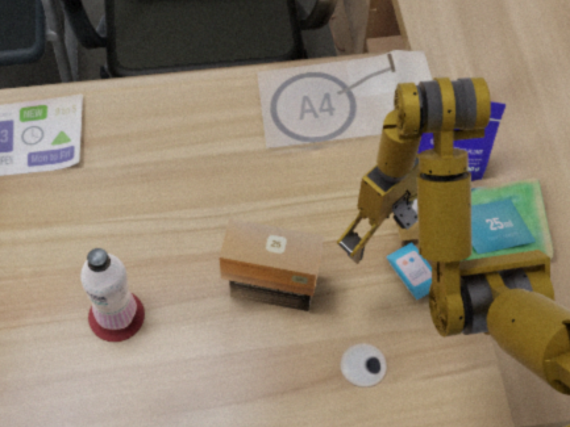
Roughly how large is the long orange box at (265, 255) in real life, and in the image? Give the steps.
True size: about 15.2 cm
Edges: (221, 247), (318, 265)
Size in pixels = sqrt((318 - 221)^2 + (265 - 247)^2) = 99 px
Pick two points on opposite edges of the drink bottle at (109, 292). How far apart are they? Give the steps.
True size: about 6.0 cm
Edges: (90, 300), (128, 286)
Size in pixels = sqrt((128 - 90)^2 + (300 - 286)^2) = 40 px
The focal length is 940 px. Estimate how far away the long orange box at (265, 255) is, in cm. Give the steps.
Distance from the camera = focal length * true size / size in pixels = 940 * 15.2 / 99 = 144.3 cm
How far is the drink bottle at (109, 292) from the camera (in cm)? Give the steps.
Distance from the camera = focal length * true size / size in pixels = 940 * 6.0 / 40 = 141.0 cm
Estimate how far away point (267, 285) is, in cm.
148.7
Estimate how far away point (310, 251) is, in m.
1.44
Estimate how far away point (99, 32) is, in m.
2.30
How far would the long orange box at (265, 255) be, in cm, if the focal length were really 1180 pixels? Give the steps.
Distance from the camera = focal length * true size / size in pixels = 1180 * 15.2 / 99 = 181.2 cm
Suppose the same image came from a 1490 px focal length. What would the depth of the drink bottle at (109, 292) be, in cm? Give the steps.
Distance from the camera = focal length * true size / size in pixels = 1490 * 6.0 / 40 = 223.5 cm
